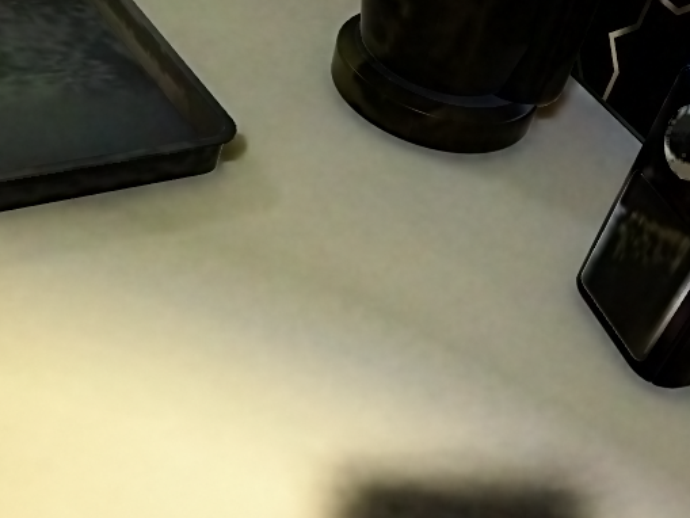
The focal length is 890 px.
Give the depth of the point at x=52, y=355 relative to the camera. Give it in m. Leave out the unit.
0.464
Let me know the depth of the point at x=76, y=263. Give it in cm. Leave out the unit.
51.3
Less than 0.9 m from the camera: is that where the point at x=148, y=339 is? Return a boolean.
true
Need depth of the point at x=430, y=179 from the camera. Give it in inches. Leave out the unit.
25.3
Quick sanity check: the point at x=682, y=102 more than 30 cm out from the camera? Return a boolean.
true
